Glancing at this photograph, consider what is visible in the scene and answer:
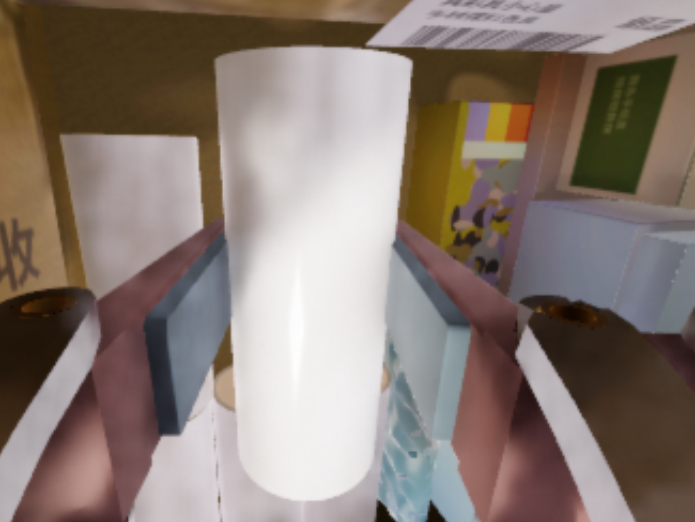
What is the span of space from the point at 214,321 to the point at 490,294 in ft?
0.163

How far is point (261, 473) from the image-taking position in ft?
0.315

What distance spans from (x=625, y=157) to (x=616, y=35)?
4.1 centimetres

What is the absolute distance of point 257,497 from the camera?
0.517 ft

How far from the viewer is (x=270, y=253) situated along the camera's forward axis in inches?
2.97

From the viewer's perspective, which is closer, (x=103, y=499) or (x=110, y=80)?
(x=103, y=499)

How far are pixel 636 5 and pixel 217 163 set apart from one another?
0.129 metres

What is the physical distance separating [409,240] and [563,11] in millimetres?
59

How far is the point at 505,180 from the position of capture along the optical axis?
16.5 cm

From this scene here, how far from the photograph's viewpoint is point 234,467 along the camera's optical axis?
6.07 inches

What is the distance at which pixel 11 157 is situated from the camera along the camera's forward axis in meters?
0.067

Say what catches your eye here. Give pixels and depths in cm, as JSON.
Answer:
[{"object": "white paper tube", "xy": [302, 170], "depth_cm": 7.0}, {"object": "box", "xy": [542, 174], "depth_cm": 15.8}]

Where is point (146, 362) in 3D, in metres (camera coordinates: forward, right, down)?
(0.048, -0.027, 0.014)

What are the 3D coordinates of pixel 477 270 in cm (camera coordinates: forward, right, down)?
(17.4, 5.3, 0.5)

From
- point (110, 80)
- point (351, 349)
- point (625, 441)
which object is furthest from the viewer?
point (110, 80)

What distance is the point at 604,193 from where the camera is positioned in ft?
0.474

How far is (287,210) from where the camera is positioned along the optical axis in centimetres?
7.2
